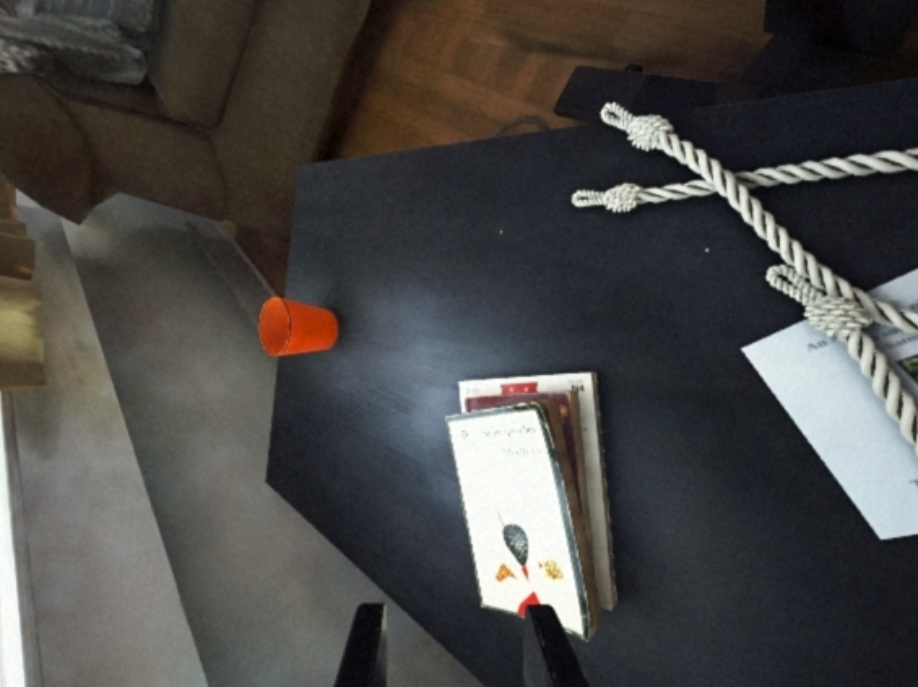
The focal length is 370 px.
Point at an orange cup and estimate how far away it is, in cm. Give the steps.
Location: (278, 314)
Edges: (260, 326), (337, 326)
Apparent size = 337 - 260 = 77 px
Actual size ≈ 10.4 cm
Depth = focal length * actual size / apparent size = 370 * 10.4 / 77 = 50.0 cm
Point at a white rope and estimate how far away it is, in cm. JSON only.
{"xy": [831, 307], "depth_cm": 21.1}
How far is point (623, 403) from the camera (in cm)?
29.7
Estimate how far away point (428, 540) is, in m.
0.437
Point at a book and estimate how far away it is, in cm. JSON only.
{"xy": [515, 466], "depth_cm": 31.0}
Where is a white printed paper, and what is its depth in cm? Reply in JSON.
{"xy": [870, 449], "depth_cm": 21.3}
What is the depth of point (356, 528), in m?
0.522
